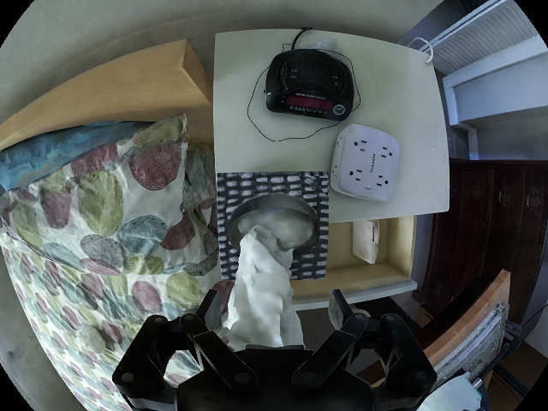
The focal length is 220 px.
Comparing how far the spot at pixel [347, 249] and the white paper towel at [260, 262] are from the camera, the farther is the spot at pixel [347, 249].
Comparing how far the patterned pillow at [62, 210] and the spot at pixel [257, 388] are from the camera, the nearer is the spot at pixel [257, 388].
The range from the camera to the white power strip at [369, 169] is 30.0 centimetres.
Between the spot at pixel [243, 290] and the white paper towel at [260, 262], the distance is 3.6 centimetres.
